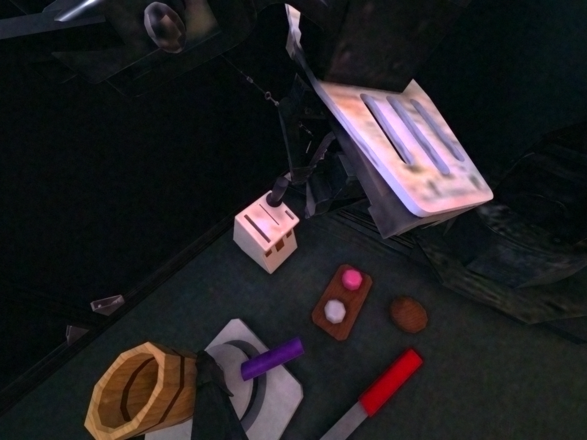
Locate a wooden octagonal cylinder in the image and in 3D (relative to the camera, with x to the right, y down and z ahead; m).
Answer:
[155,370], at (-0.108, 0.117, 0.144)

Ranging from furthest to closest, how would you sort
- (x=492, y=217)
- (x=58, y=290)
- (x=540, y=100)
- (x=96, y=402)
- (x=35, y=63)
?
(x=540, y=100)
(x=58, y=290)
(x=492, y=217)
(x=96, y=402)
(x=35, y=63)

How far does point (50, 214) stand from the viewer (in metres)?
0.223

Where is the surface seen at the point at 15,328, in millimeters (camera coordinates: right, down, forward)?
(-362, 142, 241)

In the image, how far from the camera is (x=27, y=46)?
0.031 meters

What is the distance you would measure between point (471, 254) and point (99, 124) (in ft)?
1.657

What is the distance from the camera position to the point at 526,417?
19.2 cm

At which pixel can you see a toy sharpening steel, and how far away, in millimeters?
(279,186), 223 millimeters

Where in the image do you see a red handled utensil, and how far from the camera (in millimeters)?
(372, 396), 206 millimeters

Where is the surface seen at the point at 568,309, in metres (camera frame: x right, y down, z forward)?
(0.329, 0.107, 0.221)

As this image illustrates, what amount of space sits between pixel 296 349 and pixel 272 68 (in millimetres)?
470

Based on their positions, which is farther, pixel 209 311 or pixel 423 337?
pixel 209 311

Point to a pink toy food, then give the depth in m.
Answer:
(348, 277), 0.280 m

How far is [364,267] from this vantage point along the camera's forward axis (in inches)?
12.66

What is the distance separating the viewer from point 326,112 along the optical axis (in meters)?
0.101

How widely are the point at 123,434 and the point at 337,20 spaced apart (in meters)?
0.206

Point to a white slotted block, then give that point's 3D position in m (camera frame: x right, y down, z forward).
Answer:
(270,225), at (-0.032, 0.007, 0.260)

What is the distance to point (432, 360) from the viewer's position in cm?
23.1

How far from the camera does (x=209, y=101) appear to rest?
302 millimetres

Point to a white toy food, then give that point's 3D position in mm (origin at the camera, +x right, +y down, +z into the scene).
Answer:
(338, 307), at (62, 120, 255)

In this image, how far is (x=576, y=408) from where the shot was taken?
19.2 centimetres

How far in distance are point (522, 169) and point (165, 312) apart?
53.6 centimetres

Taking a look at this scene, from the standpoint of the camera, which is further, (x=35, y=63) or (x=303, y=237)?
(x=303, y=237)
